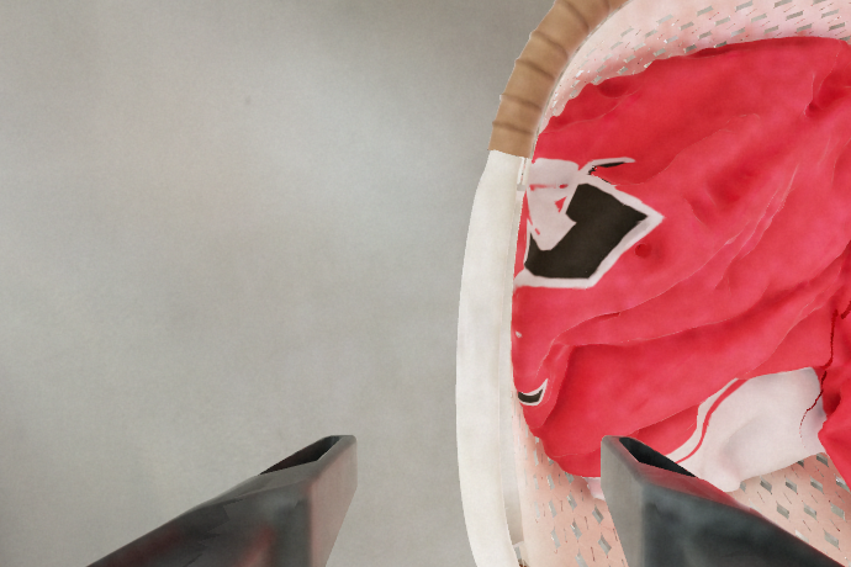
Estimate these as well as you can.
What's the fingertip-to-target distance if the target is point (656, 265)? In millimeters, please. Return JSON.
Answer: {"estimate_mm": 108}
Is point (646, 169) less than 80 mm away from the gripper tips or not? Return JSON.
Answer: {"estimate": false}
